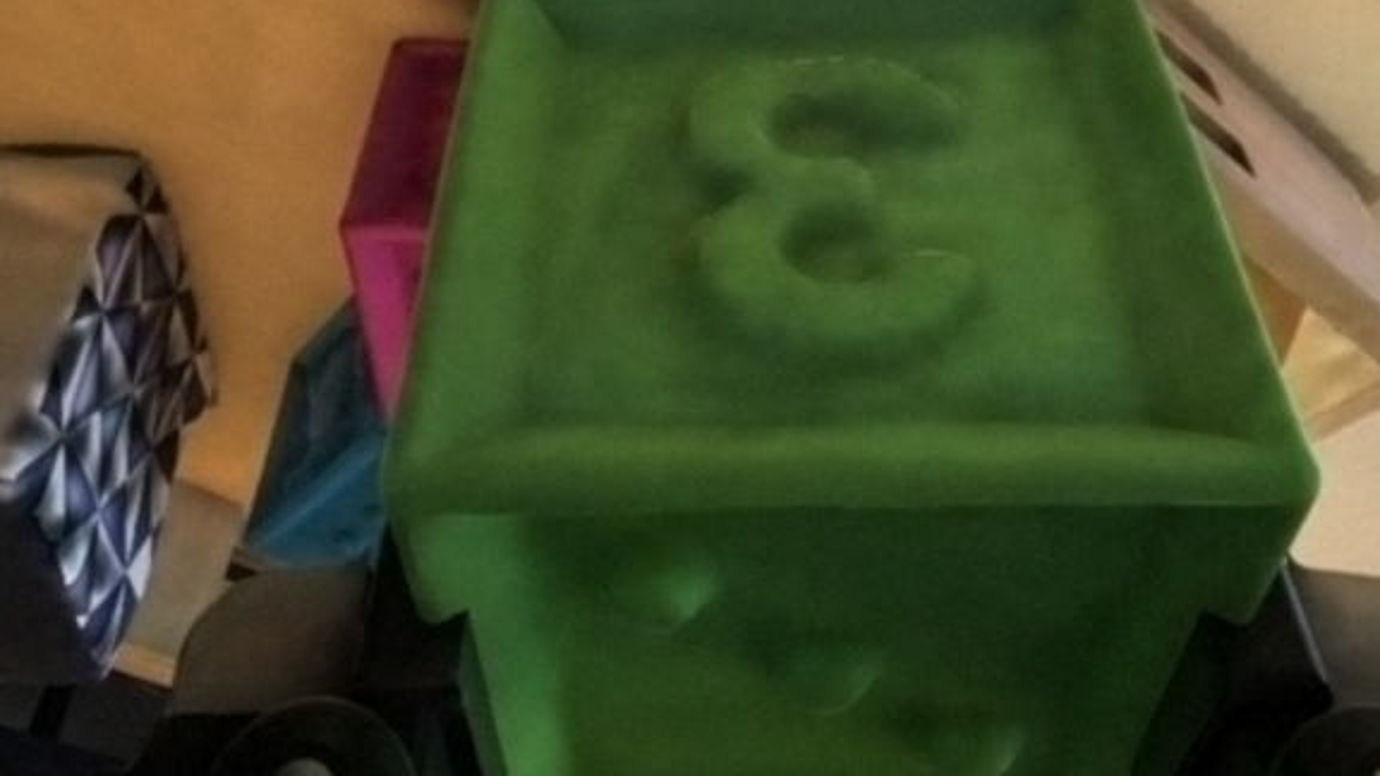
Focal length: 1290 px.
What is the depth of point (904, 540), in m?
0.08
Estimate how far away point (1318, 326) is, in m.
0.24
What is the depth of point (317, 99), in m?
0.26
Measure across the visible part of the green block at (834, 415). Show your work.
True size ≈ 5.3 cm
Edge pixels: (392, 415), (1297, 415)
Apparent size = 1297 - 392 = 905 px
